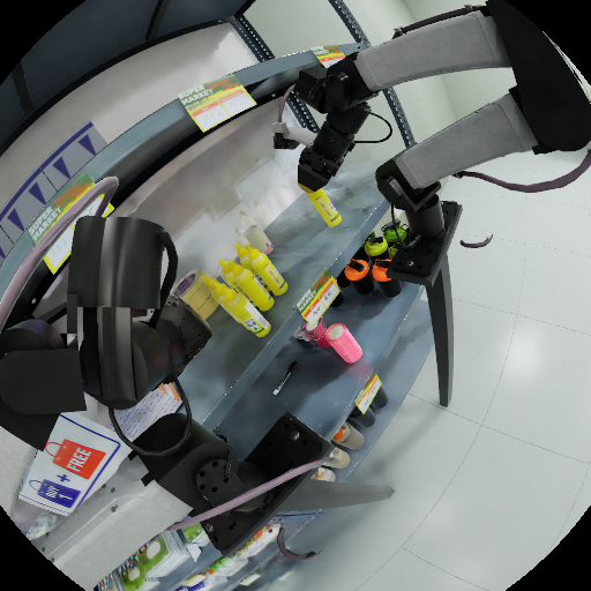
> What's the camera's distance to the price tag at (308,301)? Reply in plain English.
45.5 cm or so.
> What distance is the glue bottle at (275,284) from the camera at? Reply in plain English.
Roughly 47.2 cm.
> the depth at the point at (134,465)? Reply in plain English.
Approximately 14.2 cm.
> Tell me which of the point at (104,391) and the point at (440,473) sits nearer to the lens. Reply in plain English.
The nearer one is the point at (104,391).
